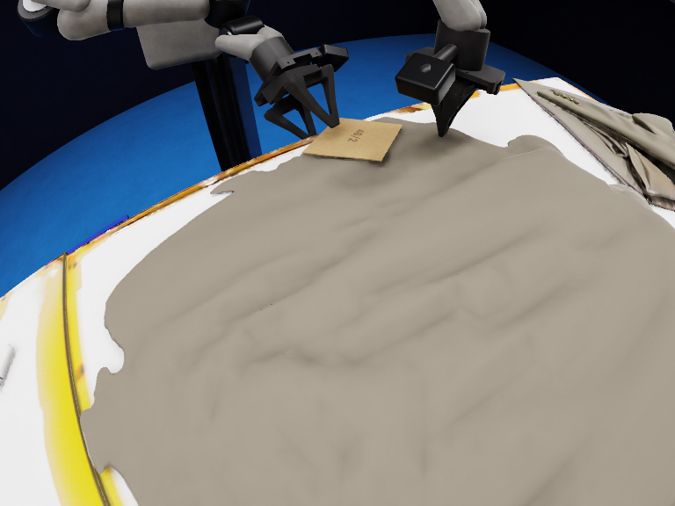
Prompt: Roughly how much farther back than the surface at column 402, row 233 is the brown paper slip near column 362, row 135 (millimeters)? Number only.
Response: 147

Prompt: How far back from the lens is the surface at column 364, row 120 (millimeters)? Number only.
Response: 395

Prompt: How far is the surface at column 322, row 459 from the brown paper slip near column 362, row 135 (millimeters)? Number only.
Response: 341

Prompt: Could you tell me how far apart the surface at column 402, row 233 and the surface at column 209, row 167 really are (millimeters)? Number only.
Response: 1709

